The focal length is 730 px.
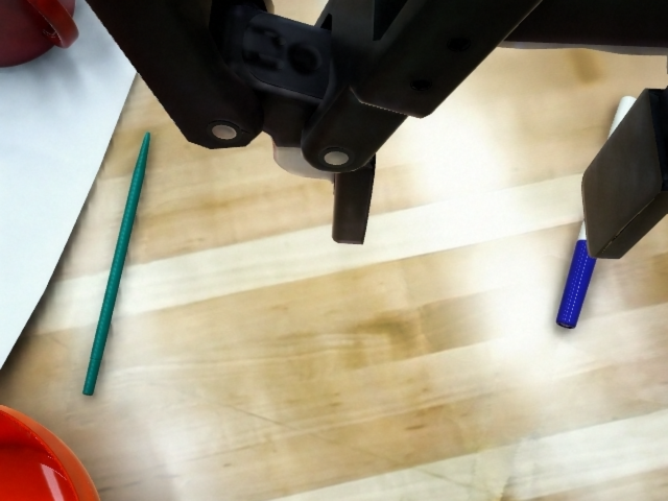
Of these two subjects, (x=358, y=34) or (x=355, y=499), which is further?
(x=355, y=499)

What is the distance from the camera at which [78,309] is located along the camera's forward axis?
381 millimetres

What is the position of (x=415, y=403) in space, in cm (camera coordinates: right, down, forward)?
(4.1, 7.7, 36.8)

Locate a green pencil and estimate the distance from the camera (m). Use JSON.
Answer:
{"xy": [138, 176], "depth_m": 0.394}

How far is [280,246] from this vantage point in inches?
15.34

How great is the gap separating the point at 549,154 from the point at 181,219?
0.675 ft

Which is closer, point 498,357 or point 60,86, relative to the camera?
point 498,357

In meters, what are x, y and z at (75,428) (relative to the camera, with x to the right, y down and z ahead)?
(-0.130, 0.089, 0.365)

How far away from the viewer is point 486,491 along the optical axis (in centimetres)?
35.7

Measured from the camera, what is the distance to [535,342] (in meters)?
0.376

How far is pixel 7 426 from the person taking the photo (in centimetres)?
33.4

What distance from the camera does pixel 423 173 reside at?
0.401 m

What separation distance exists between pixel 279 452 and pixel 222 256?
0.106 m

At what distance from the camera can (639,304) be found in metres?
0.382

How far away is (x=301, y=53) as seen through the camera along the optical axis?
120mm

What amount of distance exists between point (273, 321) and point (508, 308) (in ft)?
0.404

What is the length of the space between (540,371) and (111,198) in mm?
245

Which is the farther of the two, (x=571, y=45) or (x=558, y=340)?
(x=558, y=340)
